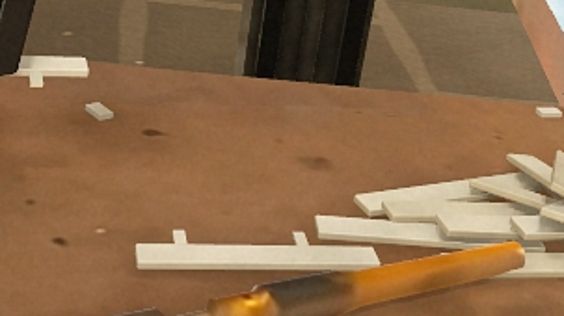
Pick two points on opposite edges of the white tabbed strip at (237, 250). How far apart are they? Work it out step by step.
True size ≈ 8.6 cm
Opposite edges: (134, 249), (374, 252)
Size in pixels = √((374 - 134)² + (252 - 249)²) = 240 px
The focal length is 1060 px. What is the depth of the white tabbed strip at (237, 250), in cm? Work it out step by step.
Distance from the camera = focal length · true size / size in pixels = 1060 · 8.6 / 240 = 38.0 cm
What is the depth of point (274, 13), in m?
0.86
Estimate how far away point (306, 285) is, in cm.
33.9
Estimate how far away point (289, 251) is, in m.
0.37
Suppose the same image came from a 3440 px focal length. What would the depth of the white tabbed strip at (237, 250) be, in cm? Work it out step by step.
Distance from the camera = focal length · true size / size in pixels = 3440 · 8.6 / 240 = 123.3 cm
